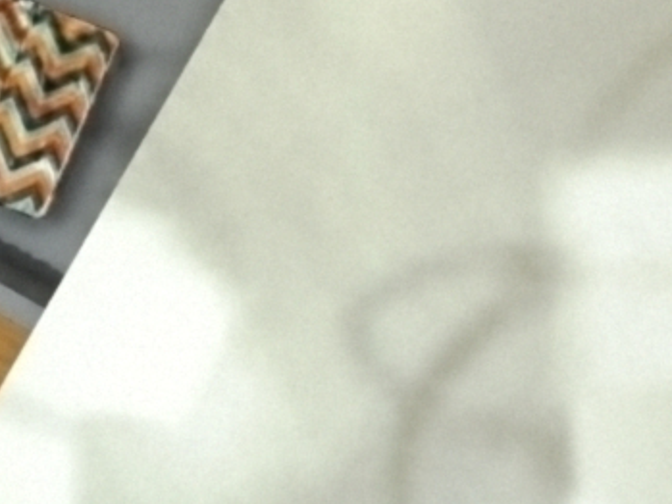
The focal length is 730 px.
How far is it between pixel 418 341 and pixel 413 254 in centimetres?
2.8

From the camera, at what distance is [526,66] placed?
24.8cm

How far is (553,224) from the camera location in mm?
247

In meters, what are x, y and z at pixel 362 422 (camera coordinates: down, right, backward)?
(0.053, 0.007, -0.238)

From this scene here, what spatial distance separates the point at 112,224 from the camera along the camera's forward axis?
232mm

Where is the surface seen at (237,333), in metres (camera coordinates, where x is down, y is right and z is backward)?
(0.026, -0.032, -0.235)

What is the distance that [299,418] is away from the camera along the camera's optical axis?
236 mm

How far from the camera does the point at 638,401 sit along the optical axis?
0.25 metres

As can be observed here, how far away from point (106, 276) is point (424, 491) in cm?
12.1

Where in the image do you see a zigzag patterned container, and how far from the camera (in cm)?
(43, 95), 35.4 cm

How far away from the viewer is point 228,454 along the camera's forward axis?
0.766ft

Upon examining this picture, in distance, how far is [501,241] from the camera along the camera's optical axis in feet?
0.80

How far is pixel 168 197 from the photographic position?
234 millimetres
